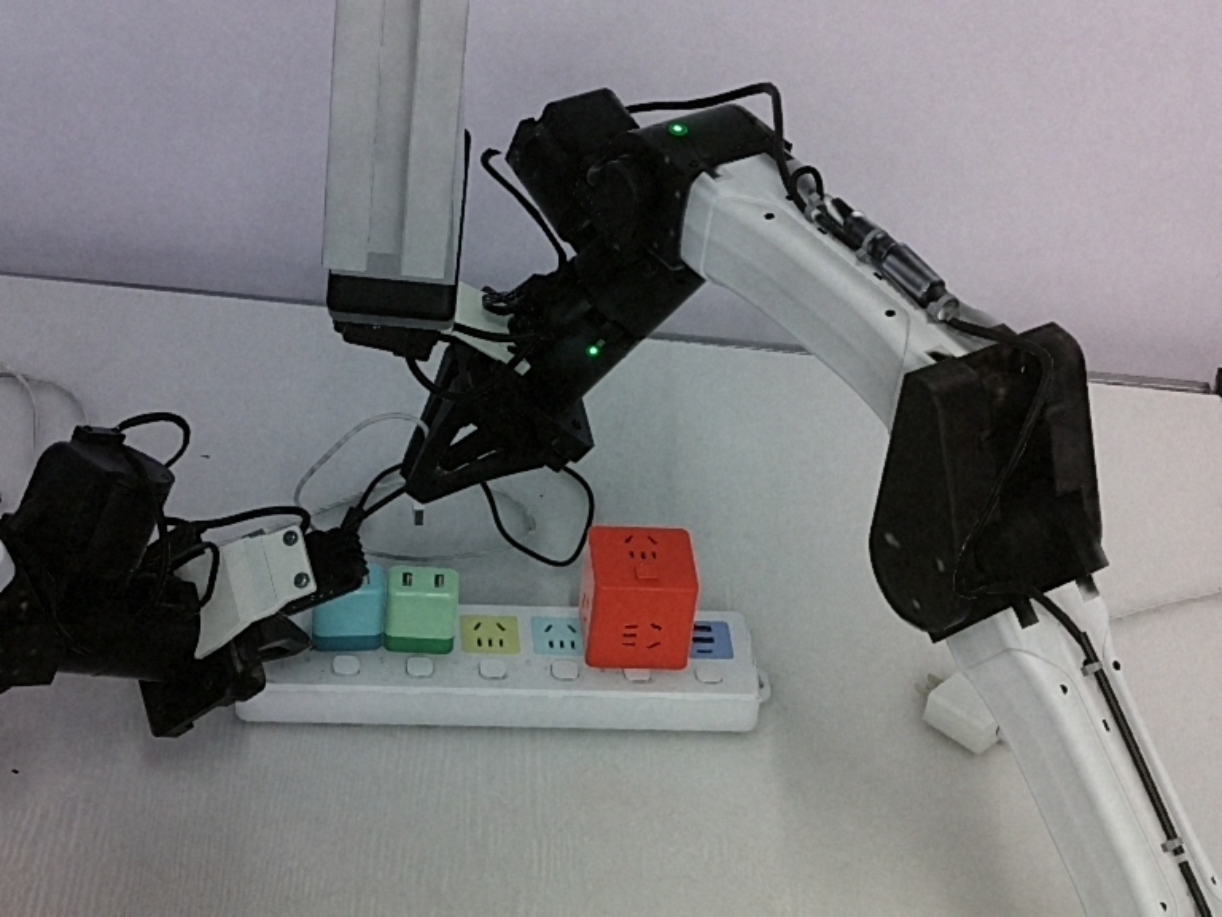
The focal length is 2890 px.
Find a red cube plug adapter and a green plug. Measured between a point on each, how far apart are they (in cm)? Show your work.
Red cube plug adapter: pixel (616, 583), depth ≈ 163.3 cm
Green plug: pixel (409, 626), depth ≈ 164.4 cm
Gap across the image ≈ 12.0 cm
Depth gap = 164.4 - 163.3 = 1.1 cm
Straight-line distance = √(gap across the image² + depth gap²) = √(12.0² + 1.1²) = 12.1 cm
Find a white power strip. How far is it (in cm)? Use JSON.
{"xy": [516, 663], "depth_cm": 166.2}
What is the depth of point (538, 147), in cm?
152.6
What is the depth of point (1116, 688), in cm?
132.7
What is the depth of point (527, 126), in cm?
153.2
